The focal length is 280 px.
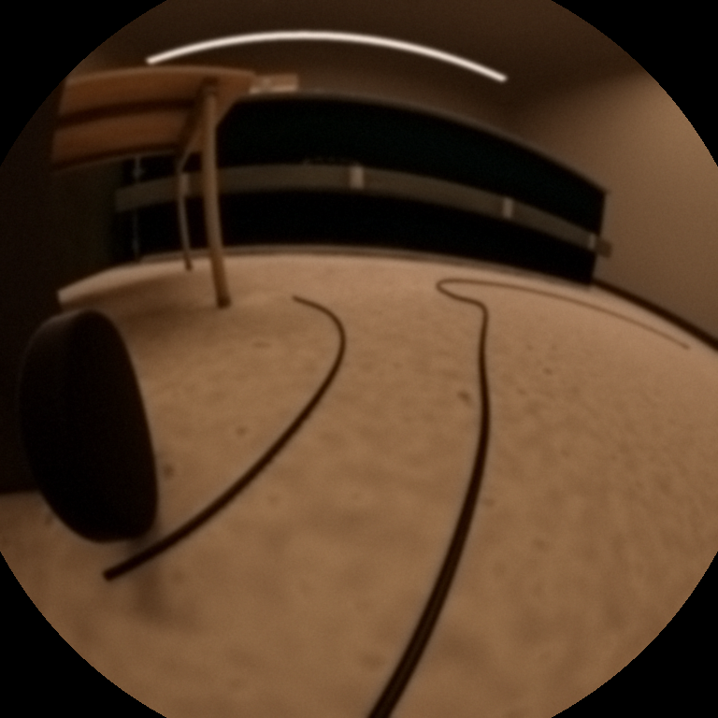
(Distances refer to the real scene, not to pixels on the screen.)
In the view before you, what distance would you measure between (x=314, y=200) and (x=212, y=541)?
54.60 inches

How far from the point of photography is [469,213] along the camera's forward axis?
1312mm

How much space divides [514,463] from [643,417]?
0.897 ft

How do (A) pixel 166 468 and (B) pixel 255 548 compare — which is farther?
(A) pixel 166 468

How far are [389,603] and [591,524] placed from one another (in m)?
0.15

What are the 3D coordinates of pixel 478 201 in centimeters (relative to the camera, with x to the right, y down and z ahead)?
(59.5, -78.6, 116.2)

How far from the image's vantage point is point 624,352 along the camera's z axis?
0.46 meters

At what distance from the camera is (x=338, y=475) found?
17.7cm

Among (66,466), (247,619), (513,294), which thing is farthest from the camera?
(513,294)

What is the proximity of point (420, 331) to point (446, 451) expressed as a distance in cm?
25.4

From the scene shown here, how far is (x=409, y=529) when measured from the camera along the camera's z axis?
142 millimetres

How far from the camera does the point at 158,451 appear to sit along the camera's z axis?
169 mm

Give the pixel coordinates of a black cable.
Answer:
(413, 647)

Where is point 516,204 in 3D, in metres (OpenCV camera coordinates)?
(0.844, -0.829, 1.180)

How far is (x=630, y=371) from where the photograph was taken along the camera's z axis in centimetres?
36.9

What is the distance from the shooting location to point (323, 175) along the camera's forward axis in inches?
40.67

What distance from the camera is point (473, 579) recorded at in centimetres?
11.0

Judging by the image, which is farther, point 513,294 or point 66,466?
point 513,294
